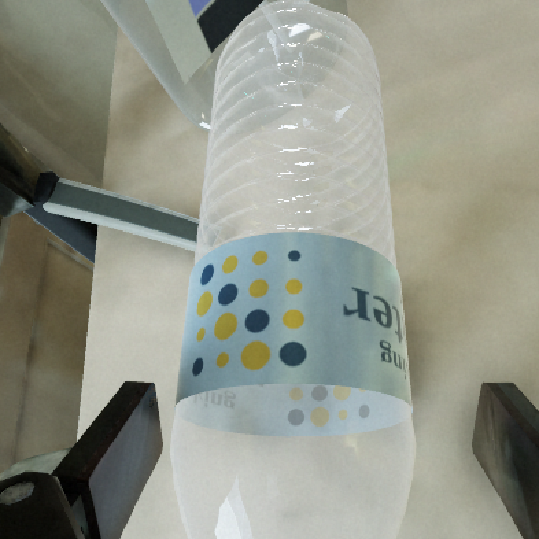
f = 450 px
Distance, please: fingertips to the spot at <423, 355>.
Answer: 41 mm
